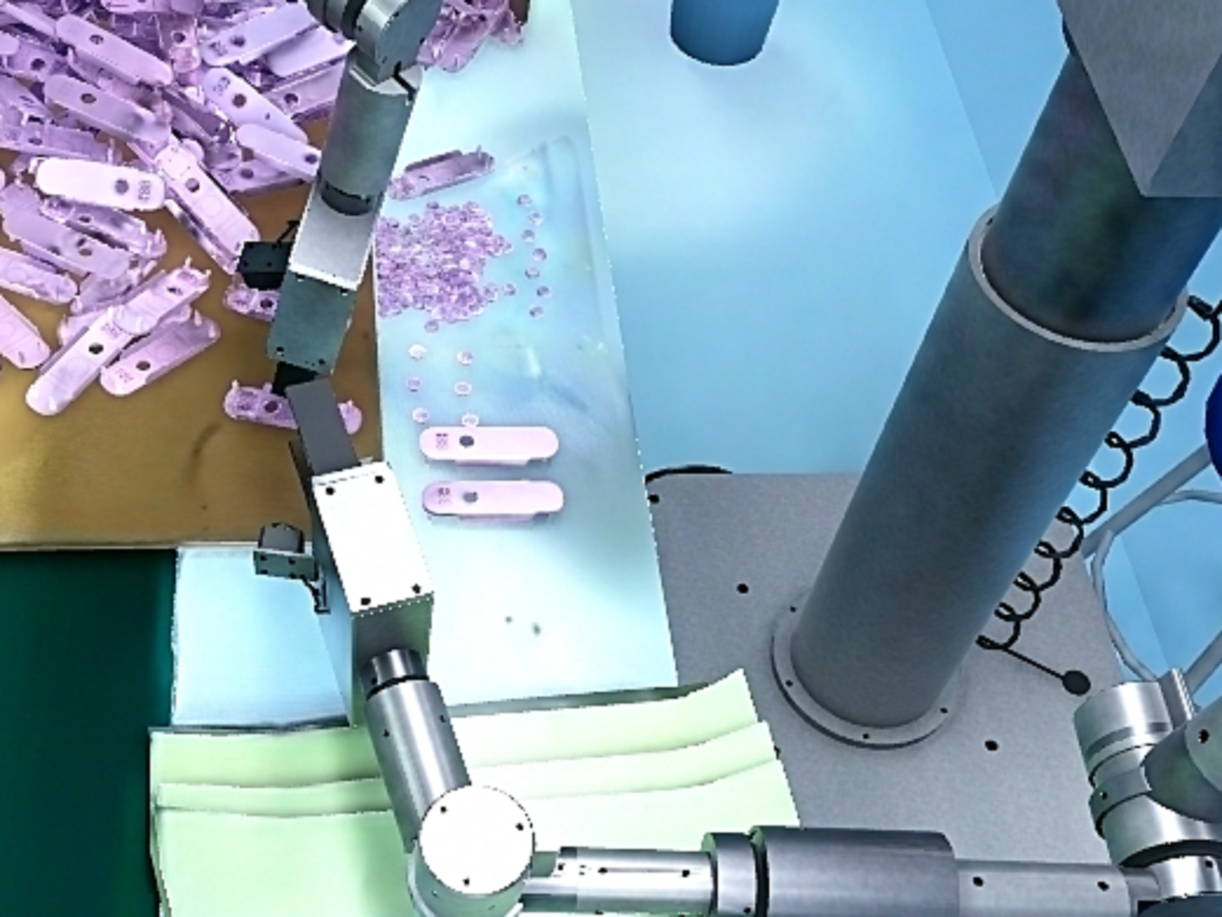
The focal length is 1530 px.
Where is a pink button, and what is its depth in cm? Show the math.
Pixel: (421, 277)
Endpoints: (375, 266), (485, 266)
Apparent size = 485 - 375 = 110 px
Physical size ≈ 8.4 cm
Distance = focal length * physical size / apparent size = 1530 * 8.4 / 110 = 116.8 cm
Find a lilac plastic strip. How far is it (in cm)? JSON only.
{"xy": [59, 381], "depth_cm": 106.4}
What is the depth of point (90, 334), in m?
1.083
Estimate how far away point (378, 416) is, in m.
1.078
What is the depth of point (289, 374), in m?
1.034
